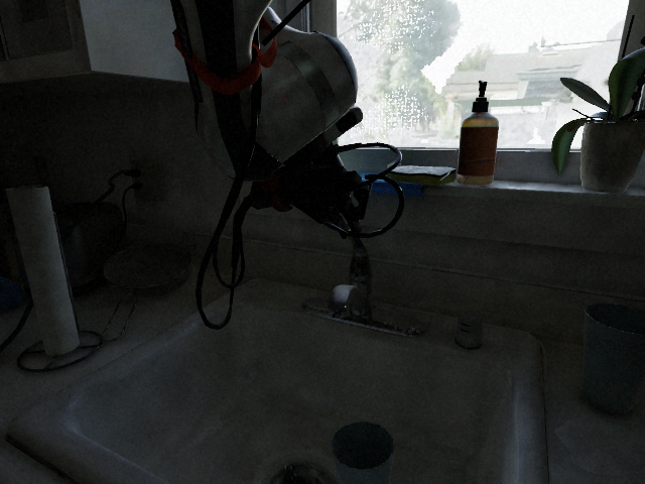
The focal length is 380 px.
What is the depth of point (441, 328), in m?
0.72
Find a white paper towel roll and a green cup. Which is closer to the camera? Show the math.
White paper towel roll: pixel (55, 318), depth ~ 63.9 cm
Green cup: pixel (602, 351), depth ~ 49.6 cm
Compare the depths: 49.6 < 63.9
Closer: green cup
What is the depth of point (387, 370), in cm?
70.3
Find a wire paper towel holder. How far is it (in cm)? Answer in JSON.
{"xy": [44, 370], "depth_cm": 61.5}
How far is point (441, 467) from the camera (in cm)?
64.6
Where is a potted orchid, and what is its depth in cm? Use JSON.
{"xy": [611, 138], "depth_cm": 58.2}
